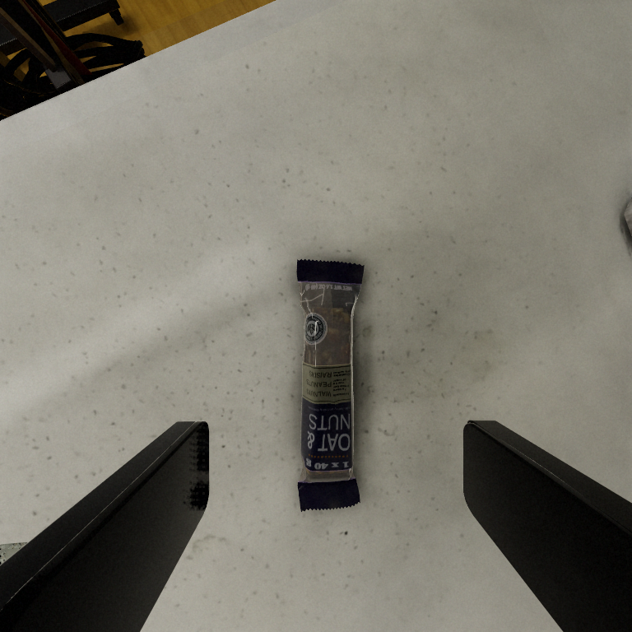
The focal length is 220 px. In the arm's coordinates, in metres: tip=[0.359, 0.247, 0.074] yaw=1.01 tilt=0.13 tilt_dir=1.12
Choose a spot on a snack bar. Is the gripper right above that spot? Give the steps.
Snack bar: pixel (333, 289)
Where the gripper would land: (307, 371)
Offset right in the picture ~ 0.017 m
Offset up in the picture ~ 0.053 m
Picture right, in the arm's axes = (cos(yaw), sin(yaw)) = (cos(1.01), sin(1.01)) = (0.532, 0.847)
Picture up, in the arm's axes = (-sin(yaw), cos(yaw)) = (-0.847, 0.532)
Move = offset right * picture right + offset up * picture up = 0.017 * (0.532, 0.847) + 0.053 * (-0.847, 0.532) = (-0.036, 0.043) m
New position = tip + move = (0.359, 0.247) + (-0.036, 0.043) = (0.323, 0.290) m
Length of the move = sqrt((-0.036)**2 + 0.043**2) = 0.056 m
Lined up (within 0.02 m)? 0.056 >= 0.02, so no
